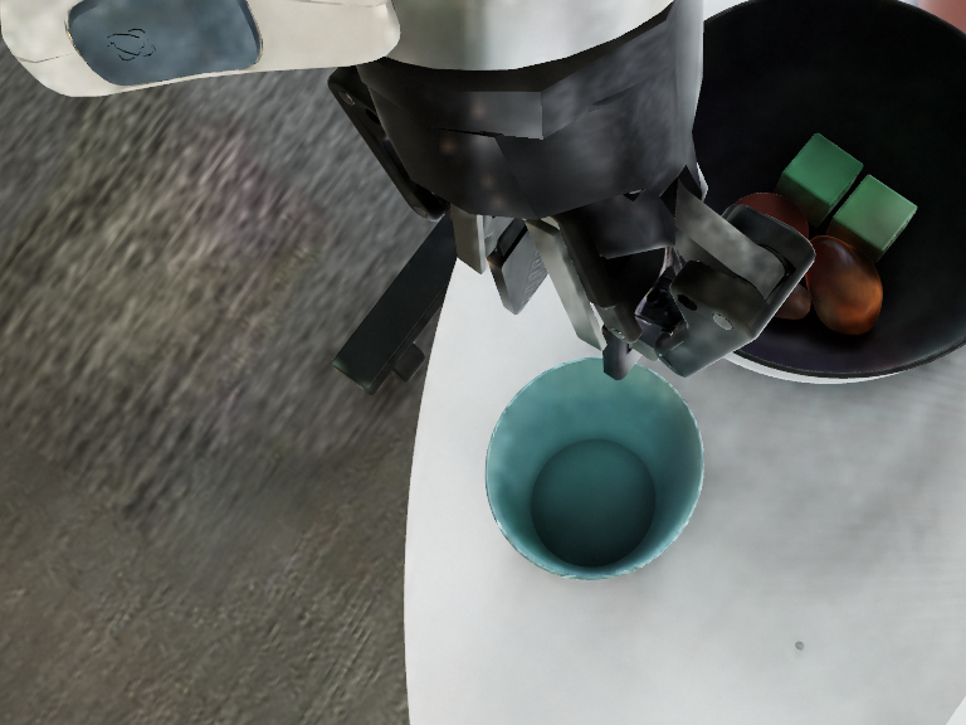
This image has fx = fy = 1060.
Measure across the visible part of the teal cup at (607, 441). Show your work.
Actual span ≈ 8.3 cm
Endpoints: (543, 570), (645, 366)
Span in the image = √((645 − 543)² + (570 − 366)²) = 228 px
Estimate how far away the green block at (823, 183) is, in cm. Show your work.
Actual span ≈ 2.7 cm
Endpoints: (793, 159), (841, 197)
Span in the image = √((841 − 793)² + (197 − 159)²) = 61 px
Depth = focal length × actual span ÷ span in the image = 1060 × 2.7 ÷ 61 = 46.9 cm
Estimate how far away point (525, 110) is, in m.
0.192
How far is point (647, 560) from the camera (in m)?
0.362
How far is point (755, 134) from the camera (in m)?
0.489
